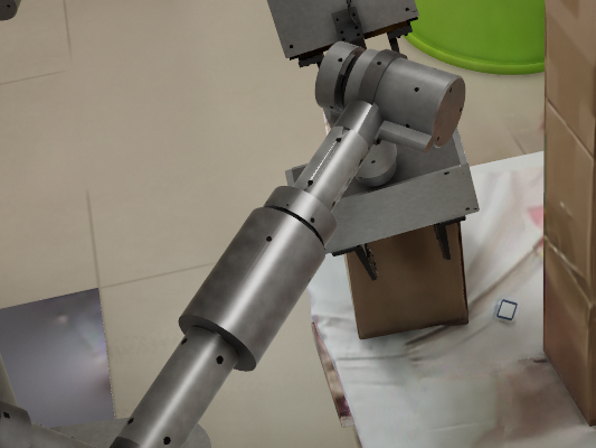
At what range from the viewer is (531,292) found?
1.35 meters

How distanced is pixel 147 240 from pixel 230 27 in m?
0.78

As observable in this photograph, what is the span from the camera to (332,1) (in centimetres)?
139.8

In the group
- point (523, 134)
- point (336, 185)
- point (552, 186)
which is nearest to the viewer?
point (336, 185)

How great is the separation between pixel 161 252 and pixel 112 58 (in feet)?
2.46

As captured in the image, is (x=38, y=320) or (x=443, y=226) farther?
(x=38, y=320)

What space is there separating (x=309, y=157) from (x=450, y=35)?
439 millimetres

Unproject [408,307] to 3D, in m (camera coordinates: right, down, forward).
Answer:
(0.109, 0.082, 1.308)

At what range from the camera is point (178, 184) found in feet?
8.16

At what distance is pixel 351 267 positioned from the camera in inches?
49.98

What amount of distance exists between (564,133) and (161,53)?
192.2 centimetres

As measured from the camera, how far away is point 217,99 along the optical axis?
272.4cm

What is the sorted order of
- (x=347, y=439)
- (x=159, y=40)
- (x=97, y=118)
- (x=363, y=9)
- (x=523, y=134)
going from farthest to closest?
(x=159, y=40) > (x=97, y=118) > (x=523, y=134) > (x=347, y=439) > (x=363, y=9)

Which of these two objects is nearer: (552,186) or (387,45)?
(552,186)

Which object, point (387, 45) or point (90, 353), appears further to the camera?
point (387, 45)

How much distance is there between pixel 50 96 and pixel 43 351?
2.741 feet

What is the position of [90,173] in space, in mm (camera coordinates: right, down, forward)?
(-402, -98, 2556)

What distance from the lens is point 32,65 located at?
294.0 cm

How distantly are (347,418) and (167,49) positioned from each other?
5.842 feet

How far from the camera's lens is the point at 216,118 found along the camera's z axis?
2.66 metres

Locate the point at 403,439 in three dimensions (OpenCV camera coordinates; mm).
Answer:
(96, 196, 1210)

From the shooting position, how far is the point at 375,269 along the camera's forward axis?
48.34 inches

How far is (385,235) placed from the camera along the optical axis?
1.15 meters
